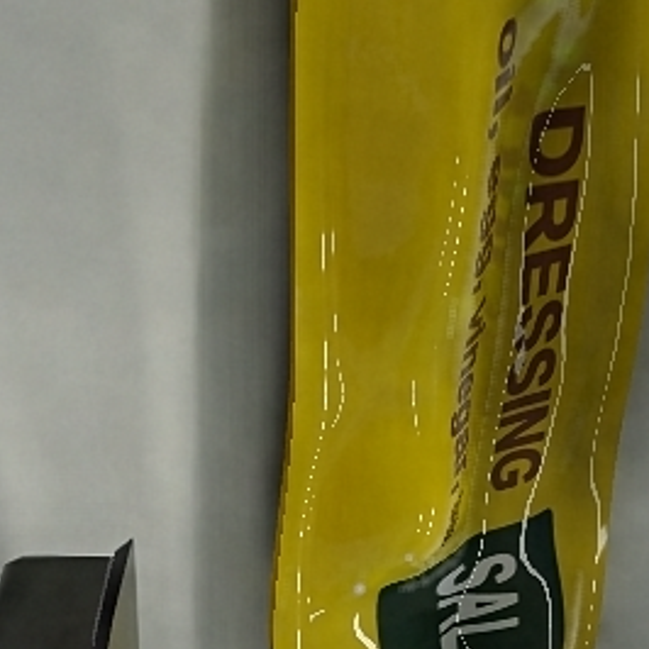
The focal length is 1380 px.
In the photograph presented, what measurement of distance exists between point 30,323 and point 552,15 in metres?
0.040

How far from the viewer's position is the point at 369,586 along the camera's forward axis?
9.3 centimetres

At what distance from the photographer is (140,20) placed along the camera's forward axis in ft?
0.266

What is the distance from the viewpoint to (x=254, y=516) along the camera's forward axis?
3.94 inches

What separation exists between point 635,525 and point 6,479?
0.046m

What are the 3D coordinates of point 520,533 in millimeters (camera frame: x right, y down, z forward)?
(14, 15, 97)

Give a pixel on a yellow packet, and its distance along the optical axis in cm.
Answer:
(442, 506), 8.7 cm

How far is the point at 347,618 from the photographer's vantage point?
9.5 cm

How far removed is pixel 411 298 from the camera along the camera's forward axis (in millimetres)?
79

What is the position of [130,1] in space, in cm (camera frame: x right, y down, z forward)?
(-1.1, -1.9, 8.0)

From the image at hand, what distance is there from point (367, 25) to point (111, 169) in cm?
2.1

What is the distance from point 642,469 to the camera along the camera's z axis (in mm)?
99

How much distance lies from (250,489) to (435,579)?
0.58 inches

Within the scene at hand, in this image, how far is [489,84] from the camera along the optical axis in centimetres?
7.3

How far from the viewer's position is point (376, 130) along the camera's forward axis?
0.247ft
